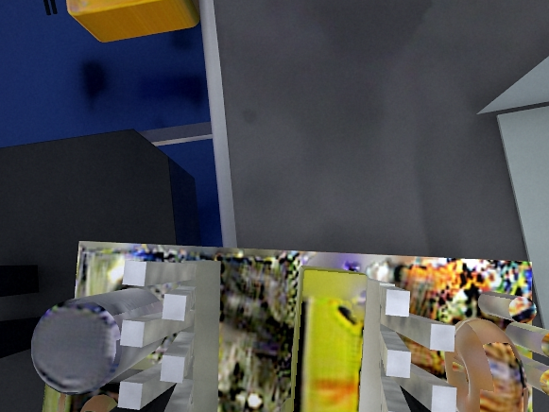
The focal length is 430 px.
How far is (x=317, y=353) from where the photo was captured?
0.086 m

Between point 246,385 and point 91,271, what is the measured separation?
0.060 metres

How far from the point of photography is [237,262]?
13.1cm

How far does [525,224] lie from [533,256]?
12 mm

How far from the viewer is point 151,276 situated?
0.075 metres

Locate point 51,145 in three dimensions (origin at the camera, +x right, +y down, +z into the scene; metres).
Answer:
(-0.420, -0.112, 0.793)

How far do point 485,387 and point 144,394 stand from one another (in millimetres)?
74

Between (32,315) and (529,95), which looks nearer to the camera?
(529,95)

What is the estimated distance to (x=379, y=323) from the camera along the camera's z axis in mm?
96

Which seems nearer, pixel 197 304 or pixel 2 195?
pixel 197 304

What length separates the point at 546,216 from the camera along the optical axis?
0.523 feet

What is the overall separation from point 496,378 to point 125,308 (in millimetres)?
87

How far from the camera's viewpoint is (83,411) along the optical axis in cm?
10.8

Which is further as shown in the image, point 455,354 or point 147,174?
point 147,174

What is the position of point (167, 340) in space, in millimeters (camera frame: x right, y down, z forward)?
(-33, 42, 129)

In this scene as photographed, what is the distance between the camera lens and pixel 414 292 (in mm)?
128

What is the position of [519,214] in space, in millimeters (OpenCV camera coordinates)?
(89, 4, 161)

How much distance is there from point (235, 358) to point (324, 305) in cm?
5.3

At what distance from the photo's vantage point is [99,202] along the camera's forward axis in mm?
774

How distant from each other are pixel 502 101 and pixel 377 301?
99 mm

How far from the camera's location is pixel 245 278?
0.429ft

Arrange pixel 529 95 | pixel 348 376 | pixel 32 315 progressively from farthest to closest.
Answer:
1. pixel 32 315
2. pixel 529 95
3. pixel 348 376

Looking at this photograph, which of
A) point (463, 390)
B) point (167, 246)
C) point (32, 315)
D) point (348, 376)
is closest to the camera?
point (348, 376)
